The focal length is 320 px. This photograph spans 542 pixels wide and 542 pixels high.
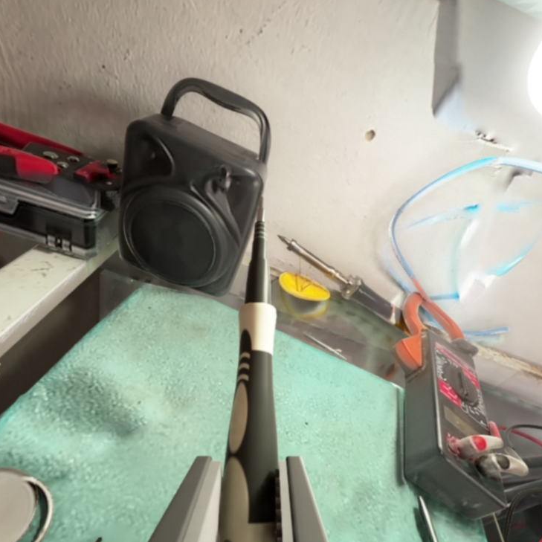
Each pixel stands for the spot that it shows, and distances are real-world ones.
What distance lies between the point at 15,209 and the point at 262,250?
0.250 m

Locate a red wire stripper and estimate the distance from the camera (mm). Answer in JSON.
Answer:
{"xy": [65, 174], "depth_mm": 260}

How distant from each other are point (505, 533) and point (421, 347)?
0.149 metres

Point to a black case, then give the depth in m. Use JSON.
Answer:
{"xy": [79, 236], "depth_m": 0.277}

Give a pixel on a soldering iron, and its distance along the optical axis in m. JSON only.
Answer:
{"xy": [356, 285], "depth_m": 0.339}

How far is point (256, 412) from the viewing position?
94 mm

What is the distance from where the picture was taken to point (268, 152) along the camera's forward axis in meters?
0.265

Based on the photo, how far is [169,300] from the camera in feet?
0.914

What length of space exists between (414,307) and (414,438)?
148mm

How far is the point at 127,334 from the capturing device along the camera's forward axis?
0.779 ft

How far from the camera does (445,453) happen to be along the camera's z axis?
20.0 cm

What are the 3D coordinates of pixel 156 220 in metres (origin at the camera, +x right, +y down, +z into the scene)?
(-0.089, -0.039, 0.252)

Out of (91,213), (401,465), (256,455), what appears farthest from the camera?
(91,213)

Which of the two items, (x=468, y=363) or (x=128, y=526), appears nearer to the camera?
(x=128, y=526)

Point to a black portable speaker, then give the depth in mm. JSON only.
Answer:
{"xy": [178, 224], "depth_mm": 251}

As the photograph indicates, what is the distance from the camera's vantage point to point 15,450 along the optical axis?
0.524 feet

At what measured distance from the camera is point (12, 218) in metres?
0.271

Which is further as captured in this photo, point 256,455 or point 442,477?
point 442,477

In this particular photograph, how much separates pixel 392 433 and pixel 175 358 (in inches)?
7.06

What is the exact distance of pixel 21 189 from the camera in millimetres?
258

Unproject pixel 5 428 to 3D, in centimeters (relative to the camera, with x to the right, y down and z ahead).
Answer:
(-14.1, 8.4, 16.6)
